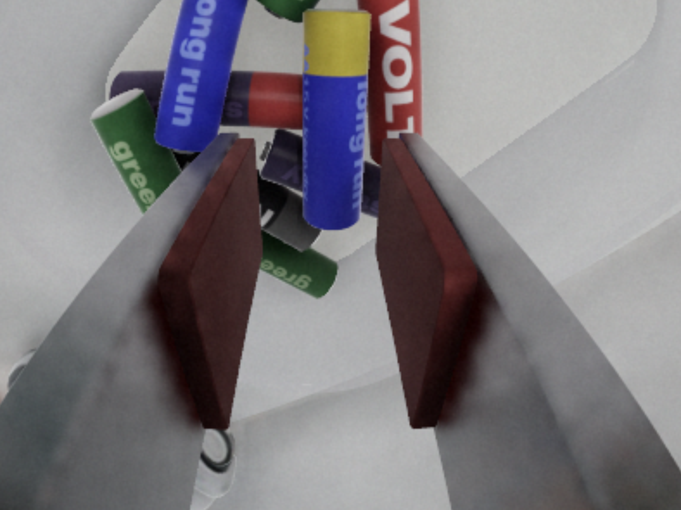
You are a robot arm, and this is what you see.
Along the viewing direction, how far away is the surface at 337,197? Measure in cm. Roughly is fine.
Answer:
About 9 cm
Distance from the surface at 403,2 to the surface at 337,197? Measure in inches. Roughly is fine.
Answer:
About 2 in
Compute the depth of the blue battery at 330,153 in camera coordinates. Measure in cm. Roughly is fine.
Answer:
About 9 cm
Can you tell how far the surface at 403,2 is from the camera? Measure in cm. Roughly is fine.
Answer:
About 8 cm
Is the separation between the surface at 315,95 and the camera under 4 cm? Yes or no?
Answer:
No
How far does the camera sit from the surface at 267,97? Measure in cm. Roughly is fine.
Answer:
About 9 cm
